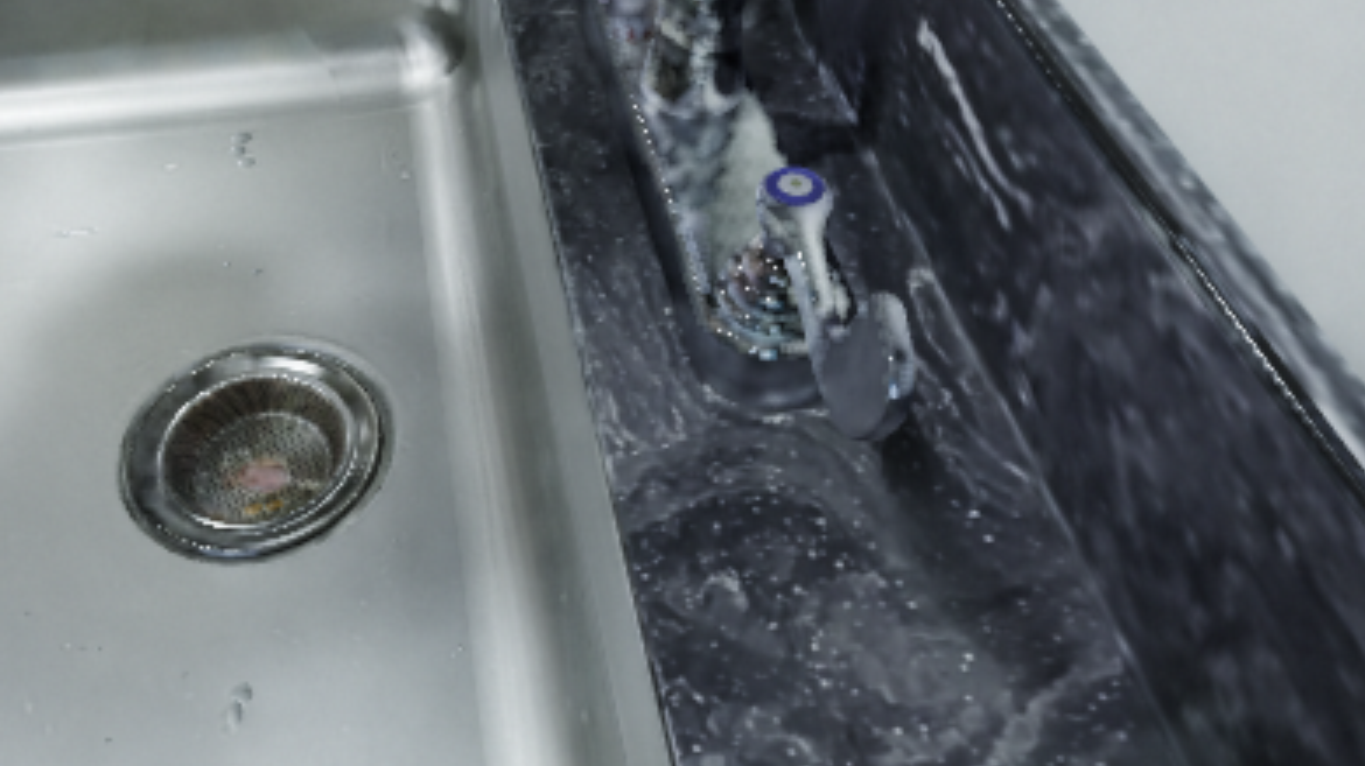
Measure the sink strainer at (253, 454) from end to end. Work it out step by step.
True span ≈ 10.9 cm
Edge pixels: (130, 454), (381, 454)
Span in the image = 381 − 130 = 251 px
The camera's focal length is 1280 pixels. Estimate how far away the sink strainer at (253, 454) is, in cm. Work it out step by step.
Distance from the camera = focal length × true span ÷ span in the image = 1280 × 10.9 ÷ 251 = 55.6 cm
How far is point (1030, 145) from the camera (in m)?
0.333
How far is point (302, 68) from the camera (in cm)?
71.9
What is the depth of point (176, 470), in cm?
55.6
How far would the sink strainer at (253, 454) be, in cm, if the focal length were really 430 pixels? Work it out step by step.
Distance from the camera = focal length × true span ÷ span in the image = 430 × 10.9 ÷ 251 = 18.7 cm
